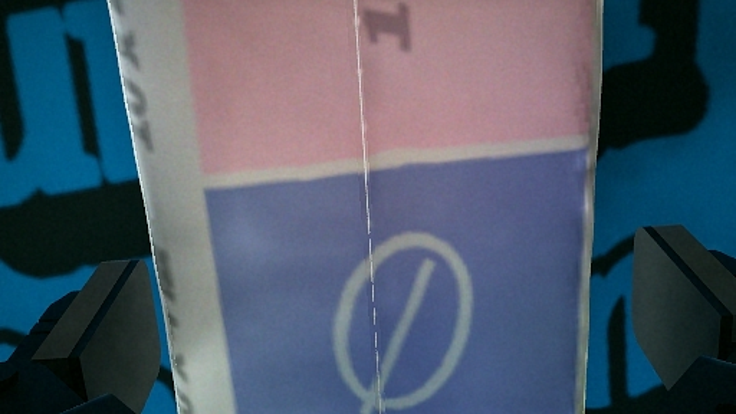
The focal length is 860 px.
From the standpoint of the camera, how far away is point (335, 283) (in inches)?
5.56

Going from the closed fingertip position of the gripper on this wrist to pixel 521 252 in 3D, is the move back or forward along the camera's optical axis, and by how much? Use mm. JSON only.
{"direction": "back", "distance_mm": 19}

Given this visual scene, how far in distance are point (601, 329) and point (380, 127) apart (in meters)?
0.092

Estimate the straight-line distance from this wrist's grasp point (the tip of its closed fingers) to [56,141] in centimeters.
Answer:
8.0

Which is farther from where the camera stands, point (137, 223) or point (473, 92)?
point (137, 223)

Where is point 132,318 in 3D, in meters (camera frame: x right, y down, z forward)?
(-0.038, 0.018, 0.139)

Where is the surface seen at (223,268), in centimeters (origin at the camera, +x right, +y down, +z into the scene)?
(-2.4, 1.0, 14.1)

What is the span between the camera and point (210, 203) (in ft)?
0.451

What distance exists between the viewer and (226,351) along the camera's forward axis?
145mm

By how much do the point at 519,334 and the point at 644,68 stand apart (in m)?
0.069

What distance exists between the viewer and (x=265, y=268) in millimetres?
140

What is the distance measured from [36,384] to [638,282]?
0.322 ft

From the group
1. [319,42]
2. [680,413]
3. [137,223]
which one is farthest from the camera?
[137,223]

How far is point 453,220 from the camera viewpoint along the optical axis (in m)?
0.138

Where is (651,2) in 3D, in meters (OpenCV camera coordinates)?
(0.058, -0.042, 0.174)

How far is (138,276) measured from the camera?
144 mm

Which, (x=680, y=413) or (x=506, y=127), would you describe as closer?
(x=680, y=413)

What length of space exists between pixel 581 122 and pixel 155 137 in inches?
2.60

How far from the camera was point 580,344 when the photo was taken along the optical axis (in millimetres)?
145

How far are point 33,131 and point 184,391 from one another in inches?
2.78

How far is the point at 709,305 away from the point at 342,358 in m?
0.060

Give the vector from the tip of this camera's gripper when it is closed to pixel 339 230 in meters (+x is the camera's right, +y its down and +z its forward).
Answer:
(-0.009, -0.009, -0.020)

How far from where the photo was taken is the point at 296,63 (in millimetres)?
130

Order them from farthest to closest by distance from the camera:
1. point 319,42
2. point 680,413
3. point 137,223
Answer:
point 137,223
point 319,42
point 680,413

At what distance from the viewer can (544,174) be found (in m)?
0.135

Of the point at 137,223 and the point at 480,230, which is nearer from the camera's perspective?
the point at 480,230

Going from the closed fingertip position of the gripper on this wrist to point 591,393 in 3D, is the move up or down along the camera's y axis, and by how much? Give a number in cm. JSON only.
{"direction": "down", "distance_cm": 3.1}
